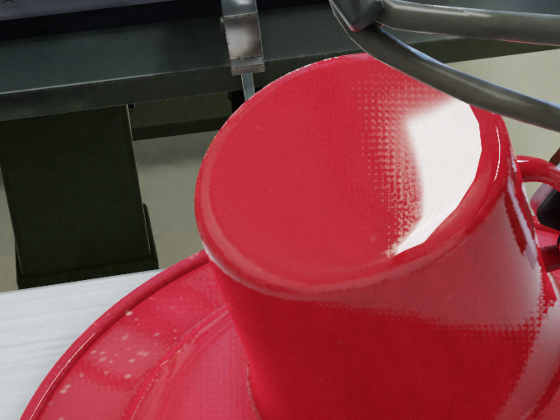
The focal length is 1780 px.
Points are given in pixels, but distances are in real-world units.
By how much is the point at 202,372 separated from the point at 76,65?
0.320 metres

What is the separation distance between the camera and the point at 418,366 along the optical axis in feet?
1.437

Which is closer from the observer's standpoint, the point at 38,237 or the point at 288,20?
the point at 288,20

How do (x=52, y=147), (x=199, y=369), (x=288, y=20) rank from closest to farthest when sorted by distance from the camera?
(x=199, y=369) → (x=288, y=20) → (x=52, y=147)

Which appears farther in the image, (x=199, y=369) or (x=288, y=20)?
(x=288, y=20)

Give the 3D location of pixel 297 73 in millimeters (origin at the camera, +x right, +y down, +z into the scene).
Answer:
(5, -35, 465)

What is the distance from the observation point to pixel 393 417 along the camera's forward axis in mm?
452

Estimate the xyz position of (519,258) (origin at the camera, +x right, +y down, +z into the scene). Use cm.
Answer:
(6.0, 1.2, 44.1)

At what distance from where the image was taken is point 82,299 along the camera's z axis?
594mm

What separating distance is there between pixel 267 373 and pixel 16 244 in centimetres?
53.7

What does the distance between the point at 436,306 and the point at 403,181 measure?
0.103 feet

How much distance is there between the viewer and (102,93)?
0.819 metres

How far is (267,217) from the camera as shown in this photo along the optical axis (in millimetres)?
434

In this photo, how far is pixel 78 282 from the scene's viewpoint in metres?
0.600

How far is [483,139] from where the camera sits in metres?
0.433

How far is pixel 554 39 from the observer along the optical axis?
1.038 ft

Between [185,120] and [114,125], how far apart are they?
41.88 inches
